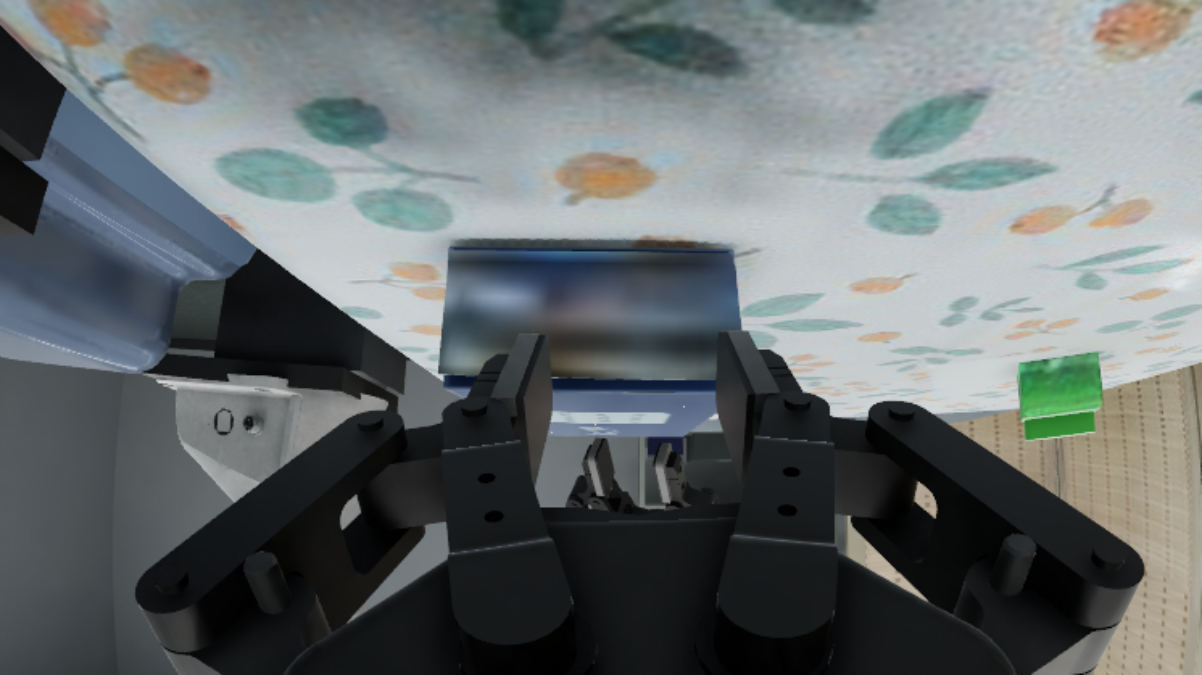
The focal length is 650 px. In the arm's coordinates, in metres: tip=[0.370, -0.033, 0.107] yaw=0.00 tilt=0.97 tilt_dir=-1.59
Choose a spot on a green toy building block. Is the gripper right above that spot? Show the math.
Green toy building block: pixel (1067, 400)
Spot straight below the gripper: (636, 191)
Offset right in the picture ≈ 0.317 m
Offset up in the picture ≈ -0.247 m
Picture right, in the arm's axes = (cos(yaw), sin(yaw)) = (cos(0.00), sin(0.00)) = (1.000, 0.000)
Picture up, in the arm's axes = (-sin(yaw), cos(yaw)) = (0.000, 1.000)
Move = offset right × picture right + offset up × picture up = 0.317 × (1.000, 0.000) + (-0.247) × (0.000, 1.000) = (0.317, -0.247) m
Goal = tip + move = (0.370, -0.033) + (0.317, -0.247) = (0.687, -0.280) m
Distance to move = √(0.317² + (-0.247)²) = 0.402 m
Lined up (within 0.02 m)? 0.402 ≥ 0.02, so no
